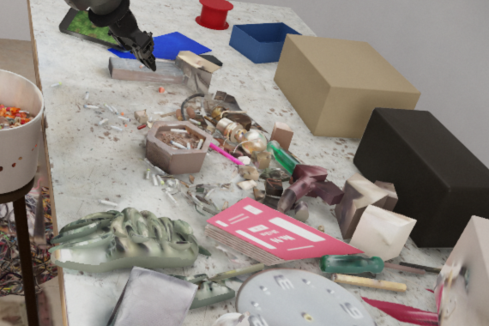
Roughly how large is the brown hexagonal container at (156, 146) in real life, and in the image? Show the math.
Physical span ≈ 10.4 cm
Edge pixels: (146, 135), (205, 158)
Span in the image = √((205 − 146)² + (158 − 135)²) = 63 px
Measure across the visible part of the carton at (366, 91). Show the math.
Physical span ≈ 31.5 cm
Edge pixels: (274, 82), (419, 97)
Span in the image = √((419 − 274)² + (97 − 82)²) = 146 px
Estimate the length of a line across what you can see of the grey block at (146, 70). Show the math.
Physical span ≈ 15.5 cm
Edge pixels: (108, 67), (183, 74)
Span in the image = √((183 − 108)² + (74 − 67)²) = 75 px
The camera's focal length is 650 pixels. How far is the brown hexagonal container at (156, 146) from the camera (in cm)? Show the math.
Distance = focal length × physical span ÷ span in the image = 650 × 10.4 ÷ 63 = 107.3 cm
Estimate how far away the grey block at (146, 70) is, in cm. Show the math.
Distance = focal length × physical span ÷ span in the image = 650 × 15.5 ÷ 75 = 134.3 cm
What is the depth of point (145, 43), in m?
1.168
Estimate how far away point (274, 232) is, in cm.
97.5
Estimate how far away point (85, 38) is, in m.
1.447
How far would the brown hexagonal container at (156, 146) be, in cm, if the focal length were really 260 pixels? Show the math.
Distance = focal length × physical span ÷ span in the image = 260 × 10.4 ÷ 63 = 42.9 cm
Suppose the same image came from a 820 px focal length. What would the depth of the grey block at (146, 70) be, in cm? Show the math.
Distance = focal length × physical span ÷ span in the image = 820 × 15.5 ÷ 75 = 169.5 cm
